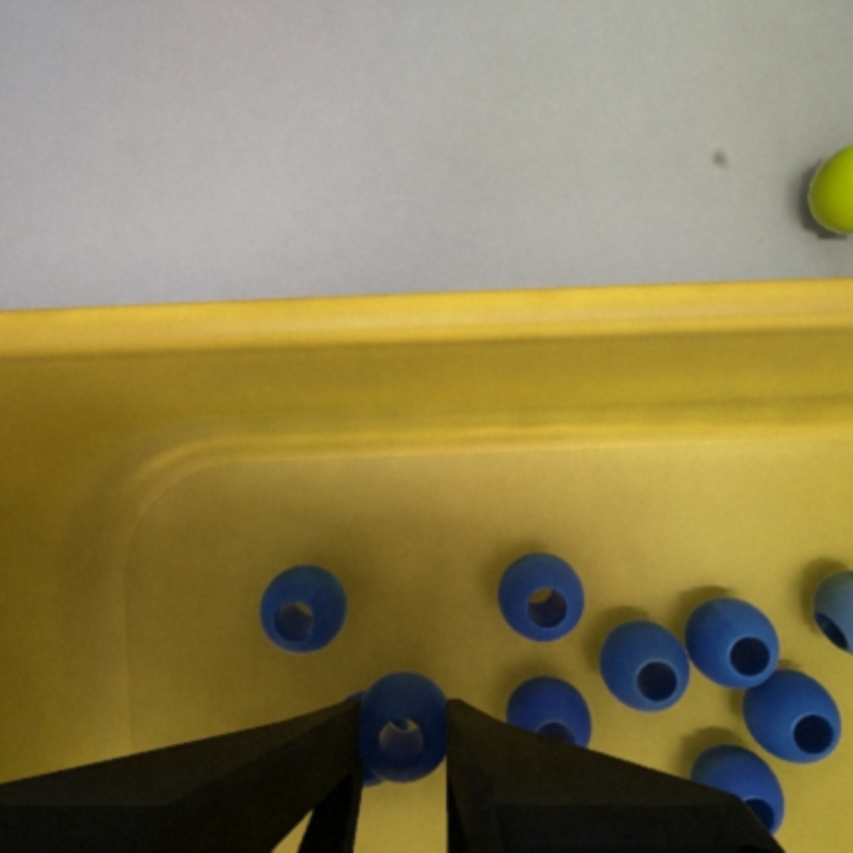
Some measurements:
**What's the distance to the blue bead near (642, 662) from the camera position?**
108 mm

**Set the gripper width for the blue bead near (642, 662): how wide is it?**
18 mm

